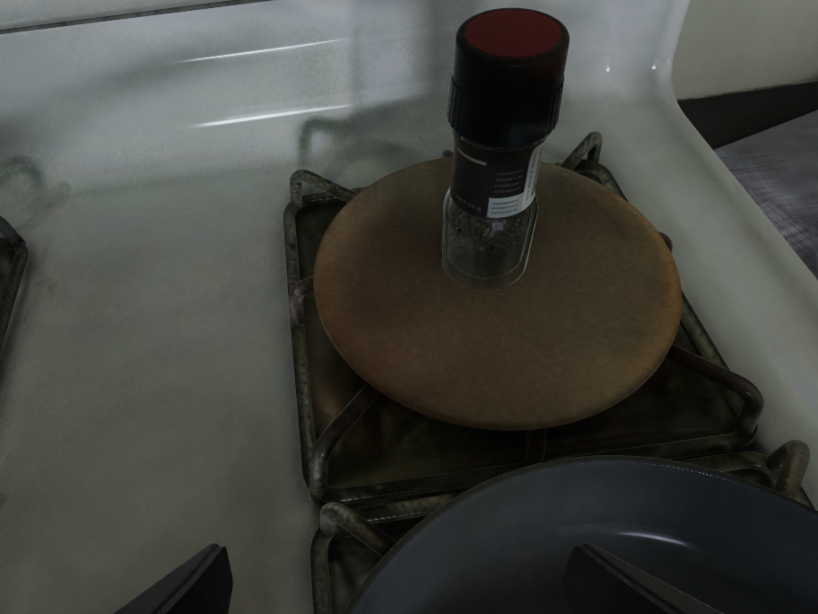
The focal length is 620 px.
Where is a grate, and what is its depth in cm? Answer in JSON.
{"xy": [742, 390], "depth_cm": 27.4}
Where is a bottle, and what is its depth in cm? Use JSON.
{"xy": [479, 258], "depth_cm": 28.6}
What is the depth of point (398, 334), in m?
0.292
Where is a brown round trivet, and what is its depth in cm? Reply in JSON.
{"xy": [594, 347], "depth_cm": 28.1}
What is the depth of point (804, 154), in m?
0.657
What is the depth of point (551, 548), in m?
0.224
